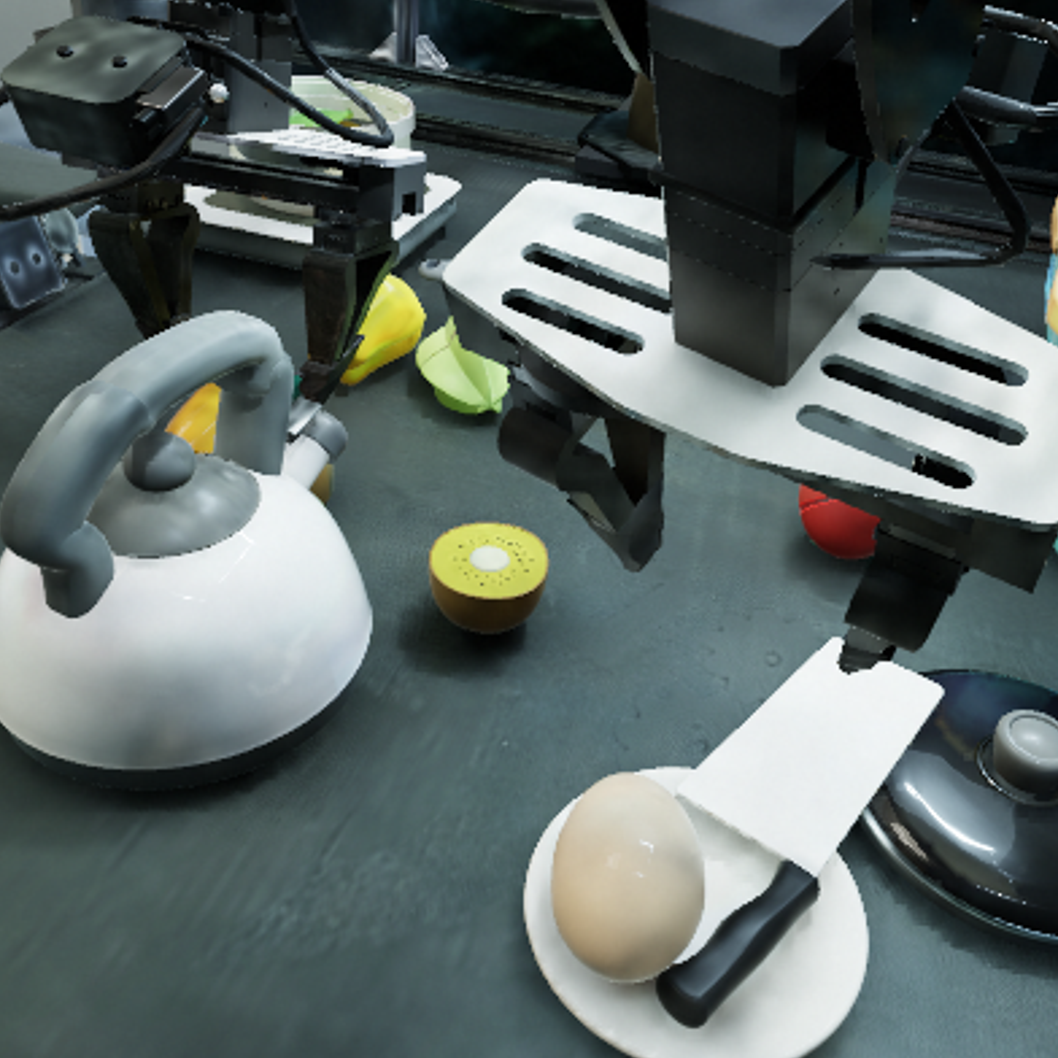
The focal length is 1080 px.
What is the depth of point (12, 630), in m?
0.33
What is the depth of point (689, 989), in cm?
28.4
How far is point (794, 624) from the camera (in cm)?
44.6
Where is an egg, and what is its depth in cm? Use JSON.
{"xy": [624, 905], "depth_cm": 27.7}
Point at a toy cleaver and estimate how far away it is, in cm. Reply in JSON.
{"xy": [819, 770], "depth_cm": 35.8}
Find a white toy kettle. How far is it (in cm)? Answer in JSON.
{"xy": [82, 635], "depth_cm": 31.7}
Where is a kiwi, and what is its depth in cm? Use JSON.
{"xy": [497, 565], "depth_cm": 40.7}
